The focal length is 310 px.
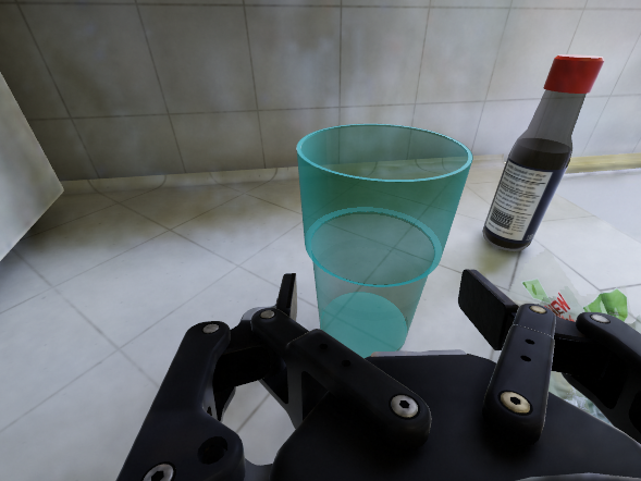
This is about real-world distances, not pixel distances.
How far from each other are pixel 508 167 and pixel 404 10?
237 millimetres

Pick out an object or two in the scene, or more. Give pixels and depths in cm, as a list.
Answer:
- teal cup (371,269): 14.5 cm
- soy sauce bottle (528,187): 26.3 cm

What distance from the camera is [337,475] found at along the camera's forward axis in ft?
0.198

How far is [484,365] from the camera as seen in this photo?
0.088m

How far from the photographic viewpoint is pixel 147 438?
0.067m

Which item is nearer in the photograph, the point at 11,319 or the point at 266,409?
the point at 266,409

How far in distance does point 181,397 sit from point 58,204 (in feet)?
1.433

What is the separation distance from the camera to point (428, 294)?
256 mm

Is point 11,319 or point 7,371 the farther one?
point 11,319

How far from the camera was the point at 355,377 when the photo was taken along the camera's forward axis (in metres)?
0.076

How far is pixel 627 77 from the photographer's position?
1.486 ft

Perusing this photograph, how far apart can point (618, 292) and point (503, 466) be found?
23.6 centimetres

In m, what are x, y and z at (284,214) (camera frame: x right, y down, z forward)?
(-0.042, -0.031, 0.366)

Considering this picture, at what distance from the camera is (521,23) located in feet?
1.275

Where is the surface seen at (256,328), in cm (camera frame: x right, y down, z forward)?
(-2.2, 3.0, 10.5)

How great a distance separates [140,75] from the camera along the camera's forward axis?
361 mm

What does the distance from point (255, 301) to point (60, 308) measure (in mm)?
152

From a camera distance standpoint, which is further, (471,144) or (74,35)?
(471,144)
